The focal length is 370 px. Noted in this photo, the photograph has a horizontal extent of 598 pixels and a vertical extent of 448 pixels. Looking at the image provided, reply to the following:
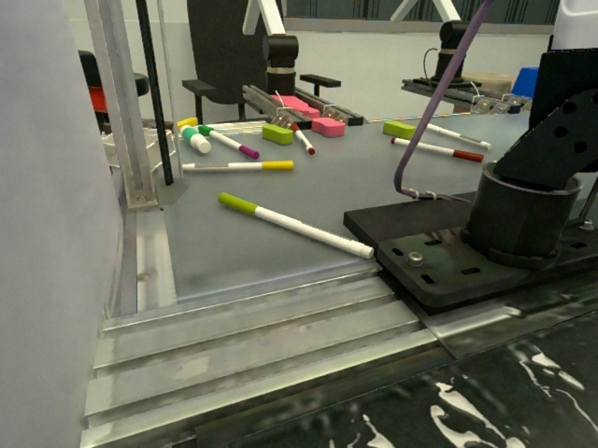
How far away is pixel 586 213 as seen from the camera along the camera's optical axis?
1.000ft

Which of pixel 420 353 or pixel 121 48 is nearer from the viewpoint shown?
pixel 420 353

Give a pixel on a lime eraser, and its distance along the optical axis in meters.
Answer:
(276, 134), 0.578 meters

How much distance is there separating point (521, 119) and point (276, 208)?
0.662 m

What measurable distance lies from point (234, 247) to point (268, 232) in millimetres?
39

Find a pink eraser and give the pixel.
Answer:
[330,124]

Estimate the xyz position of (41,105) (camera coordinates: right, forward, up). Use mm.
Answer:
(-129, 185, 59)

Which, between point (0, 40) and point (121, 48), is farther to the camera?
point (121, 48)

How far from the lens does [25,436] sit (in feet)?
0.444

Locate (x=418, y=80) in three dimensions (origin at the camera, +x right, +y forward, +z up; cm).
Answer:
(34.6, 107.3, 41.6)

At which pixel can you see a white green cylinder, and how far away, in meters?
(187,133), 0.557 meters

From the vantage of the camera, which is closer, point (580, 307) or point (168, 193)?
point (580, 307)

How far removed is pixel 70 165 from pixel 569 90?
0.954 ft

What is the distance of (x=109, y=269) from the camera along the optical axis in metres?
0.270

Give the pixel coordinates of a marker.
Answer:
(318, 232)

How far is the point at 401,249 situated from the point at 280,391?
13.9cm

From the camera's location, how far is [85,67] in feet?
1.329

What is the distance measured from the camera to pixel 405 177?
1.548 ft

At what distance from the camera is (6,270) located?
0.450 ft

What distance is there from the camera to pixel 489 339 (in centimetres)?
23.6

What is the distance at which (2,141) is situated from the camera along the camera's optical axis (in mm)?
144
